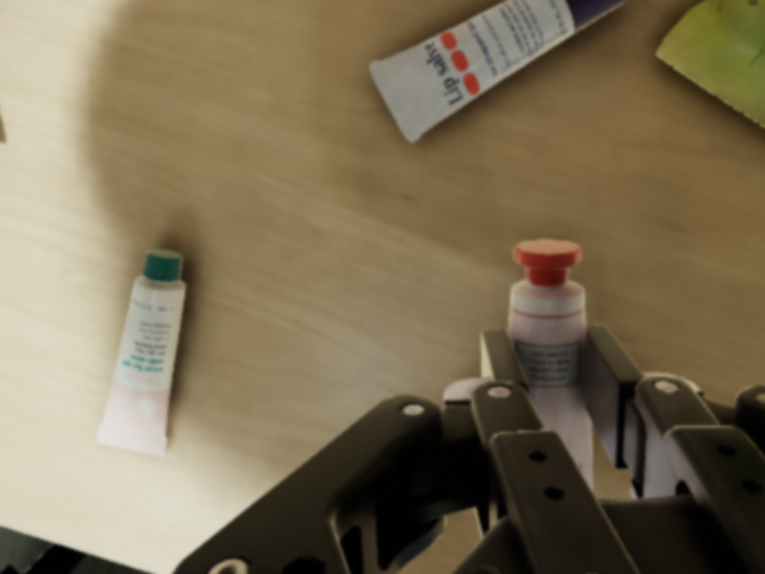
Relative to where the gripper currently aims, the yellow green packet at <762, 47> lies 3 inches to the right and 3 inches up.
You point straight at the white tube at <418, 78> after moving 1 inch to the left and 3 inches up.
